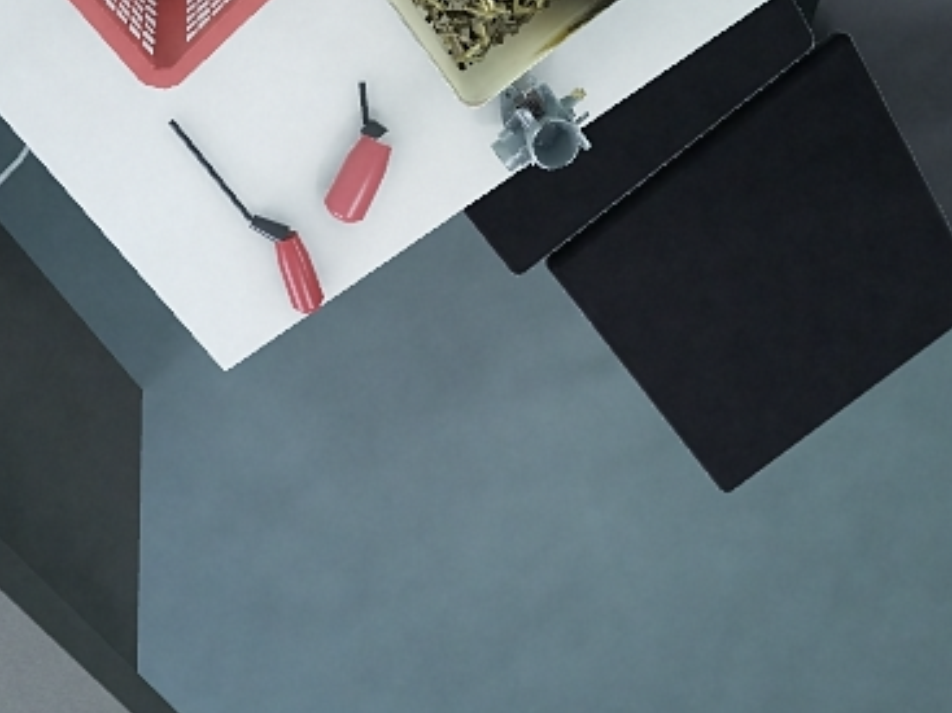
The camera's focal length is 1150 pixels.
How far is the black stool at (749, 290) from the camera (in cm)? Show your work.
True span ≈ 41.5 cm
Edges: (633, 381), (915, 162)
Span in pixels = √((915 − 633)² + (381 − 162)²) = 357 px
Distance = focal length × true span ÷ span in pixels = 1150 × 41.5 ÷ 357 = 133.7 cm
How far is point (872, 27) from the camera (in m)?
1.437
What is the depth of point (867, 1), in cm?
142.0
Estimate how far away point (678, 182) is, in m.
1.293
